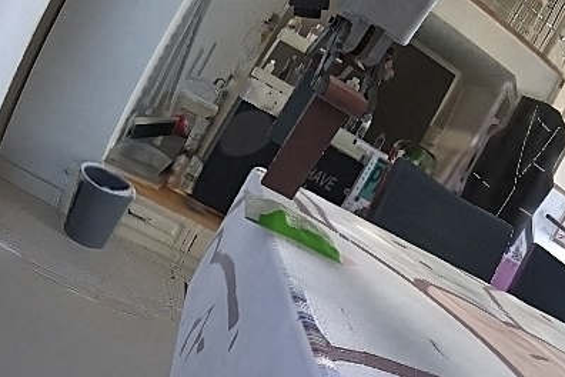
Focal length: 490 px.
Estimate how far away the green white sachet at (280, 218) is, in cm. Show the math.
True size ~ 6.3 cm
Edges: (245, 202), (333, 244)
Size in the image = sqrt((333 - 245)**2 + (244 - 202)**2) = 98 px
Distance = focal length * true size / size in the image = 490 * 6.3 / 98 = 31.5 cm
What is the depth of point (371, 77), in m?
0.27
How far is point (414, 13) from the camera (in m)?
0.25
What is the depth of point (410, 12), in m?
0.25
